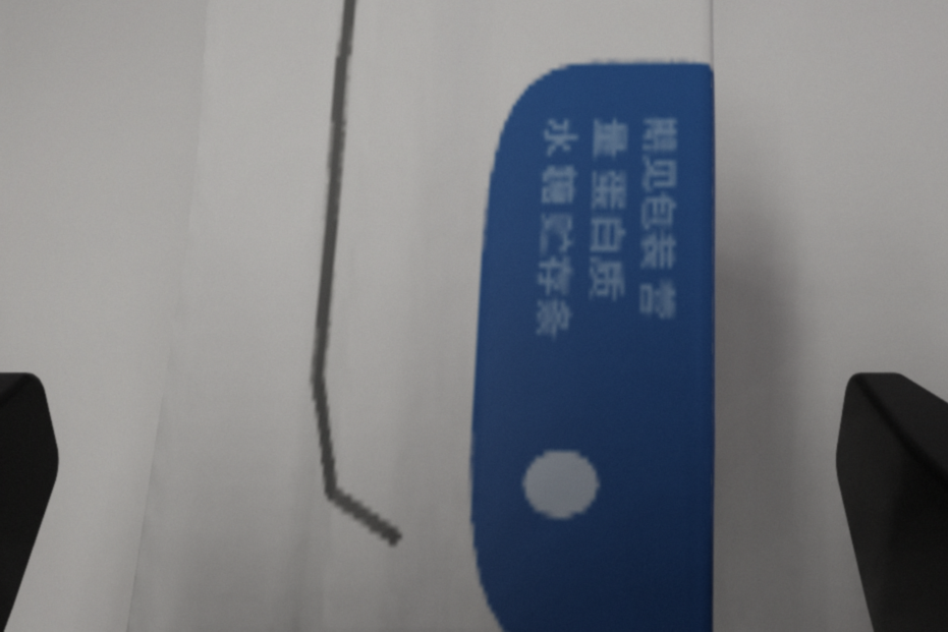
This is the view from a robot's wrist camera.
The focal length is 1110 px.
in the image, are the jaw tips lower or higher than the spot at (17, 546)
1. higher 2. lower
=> 1
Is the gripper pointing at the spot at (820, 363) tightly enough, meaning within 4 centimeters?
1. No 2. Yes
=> 1
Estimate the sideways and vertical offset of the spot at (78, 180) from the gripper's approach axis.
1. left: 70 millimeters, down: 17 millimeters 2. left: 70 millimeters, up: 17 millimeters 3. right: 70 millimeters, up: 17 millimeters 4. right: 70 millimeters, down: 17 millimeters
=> 1
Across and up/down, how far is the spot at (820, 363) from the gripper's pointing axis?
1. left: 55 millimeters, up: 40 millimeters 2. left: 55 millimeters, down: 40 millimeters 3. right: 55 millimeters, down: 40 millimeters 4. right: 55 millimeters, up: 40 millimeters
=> 3
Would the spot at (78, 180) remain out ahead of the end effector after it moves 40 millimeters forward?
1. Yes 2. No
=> 1
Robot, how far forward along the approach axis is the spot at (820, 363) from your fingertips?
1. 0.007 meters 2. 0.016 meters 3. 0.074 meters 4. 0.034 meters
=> 3
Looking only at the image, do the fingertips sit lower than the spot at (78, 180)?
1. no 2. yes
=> 2
